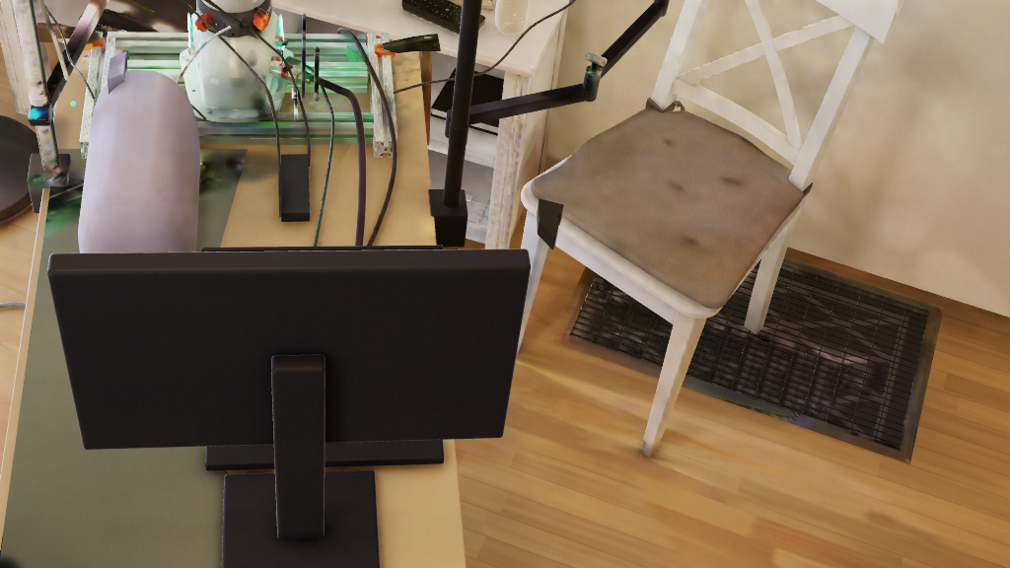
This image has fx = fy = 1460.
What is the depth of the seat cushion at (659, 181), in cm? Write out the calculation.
Physical span ≈ 40.8 cm
Endpoints: (594, 136), (761, 251)
Apparent span = √((761 − 594)² + (251 − 136)²) = 203 px
Distance = focal length × physical span / apparent span = 1460 × 40.8 / 203 = 293.4 cm
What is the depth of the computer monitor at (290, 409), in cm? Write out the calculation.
Physical span ≈ 50.3 cm
Endpoints: (76, 411), (507, 407)
Apparent span = √((507 − 76)² + (411 − 407)²) = 431 px
Distance = focal length × physical span / apparent span = 1460 × 50.3 / 431 = 170.4 cm
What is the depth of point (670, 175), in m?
2.80
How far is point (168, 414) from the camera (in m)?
1.70
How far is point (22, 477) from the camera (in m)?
1.91
